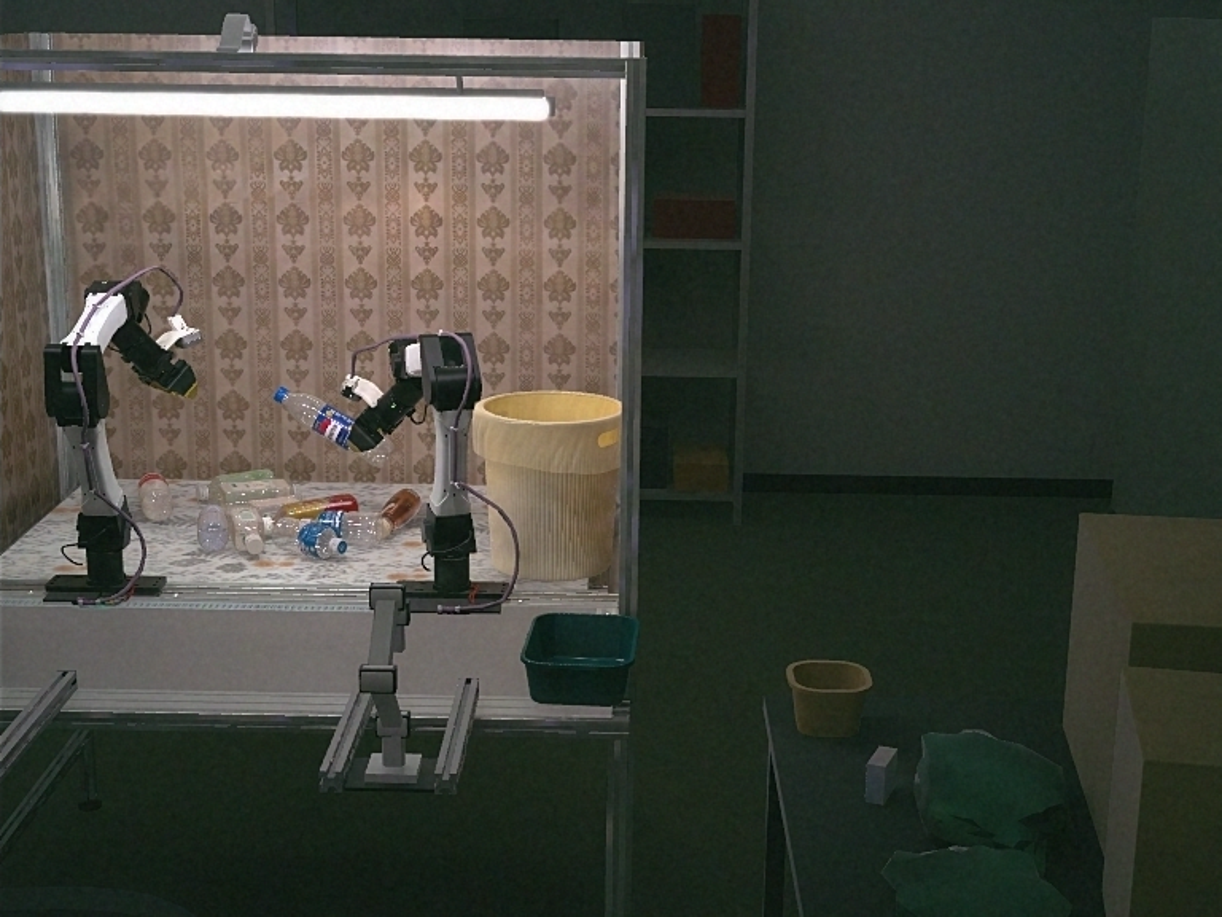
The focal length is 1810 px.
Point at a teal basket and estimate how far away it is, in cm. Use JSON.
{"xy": [597, 656], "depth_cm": 287.9}
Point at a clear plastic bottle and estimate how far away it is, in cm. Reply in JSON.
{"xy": [319, 409], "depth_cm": 343.0}
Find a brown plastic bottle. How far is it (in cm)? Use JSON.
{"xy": [401, 503], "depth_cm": 357.2}
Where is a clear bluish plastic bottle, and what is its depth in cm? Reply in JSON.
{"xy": [212, 526], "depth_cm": 339.5}
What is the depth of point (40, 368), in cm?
378.7
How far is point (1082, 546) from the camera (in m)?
2.560
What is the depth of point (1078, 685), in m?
2.549
